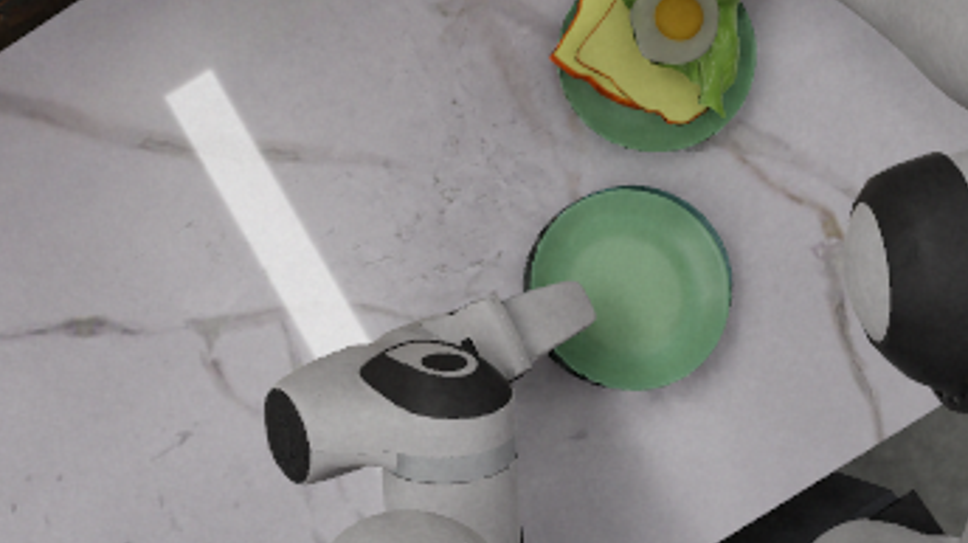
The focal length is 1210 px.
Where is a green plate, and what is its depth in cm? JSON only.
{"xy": [645, 324], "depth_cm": 107.1}
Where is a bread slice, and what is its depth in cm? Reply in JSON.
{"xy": [620, 49], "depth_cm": 108.7}
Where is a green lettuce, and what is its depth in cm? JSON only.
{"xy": [713, 88], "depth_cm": 107.3}
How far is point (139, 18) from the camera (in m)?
1.16
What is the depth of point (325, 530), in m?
1.12
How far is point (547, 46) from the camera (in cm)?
112.9
